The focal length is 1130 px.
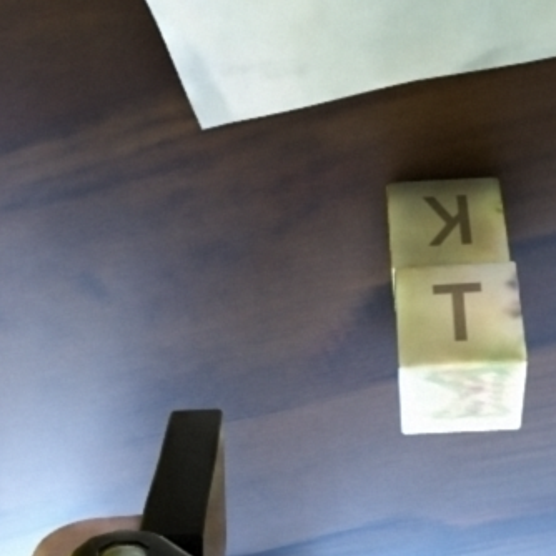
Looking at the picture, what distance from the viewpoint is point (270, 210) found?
12.23 inches

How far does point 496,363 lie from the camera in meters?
0.259

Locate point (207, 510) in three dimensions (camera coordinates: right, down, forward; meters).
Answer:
(-0.008, 0.027, 0.129)

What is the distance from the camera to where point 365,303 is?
34.0 cm

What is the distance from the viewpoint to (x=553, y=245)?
0.318 m

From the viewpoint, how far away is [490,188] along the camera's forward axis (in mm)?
294

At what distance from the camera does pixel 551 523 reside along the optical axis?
44.4 centimetres

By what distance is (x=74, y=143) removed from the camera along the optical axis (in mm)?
294

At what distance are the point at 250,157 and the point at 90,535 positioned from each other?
18.0 centimetres

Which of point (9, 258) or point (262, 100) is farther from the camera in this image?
point (9, 258)

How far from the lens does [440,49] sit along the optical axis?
0.864ft

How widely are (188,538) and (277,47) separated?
16.4cm

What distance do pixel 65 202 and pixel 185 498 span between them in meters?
0.192

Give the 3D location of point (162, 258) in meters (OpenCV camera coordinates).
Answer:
(-0.033, -0.005, 0.327)

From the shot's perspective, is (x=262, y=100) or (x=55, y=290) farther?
(x=55, y=290)

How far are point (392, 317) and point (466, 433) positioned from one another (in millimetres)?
73

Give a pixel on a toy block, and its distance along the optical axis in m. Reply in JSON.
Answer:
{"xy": [441, 383], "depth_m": 0.265}
